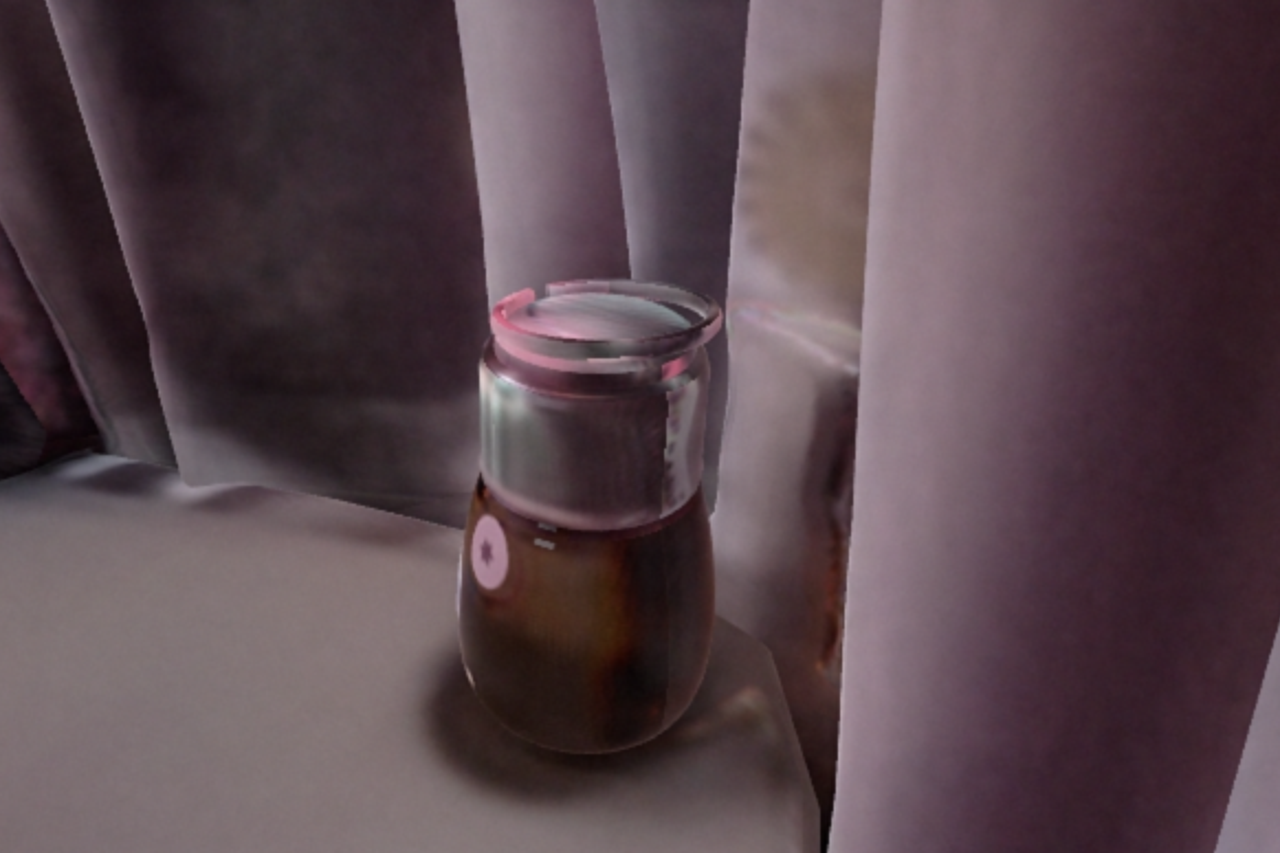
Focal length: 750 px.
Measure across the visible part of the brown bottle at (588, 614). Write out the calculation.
Real size ≈ 7.7 cm
Endpoints: (457, 609), (714, 619)
Size in pixels = √((714 − 457)² + (619 − 609)²) = 257 px
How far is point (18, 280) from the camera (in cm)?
34.3
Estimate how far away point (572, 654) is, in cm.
20.4
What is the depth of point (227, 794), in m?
0.227
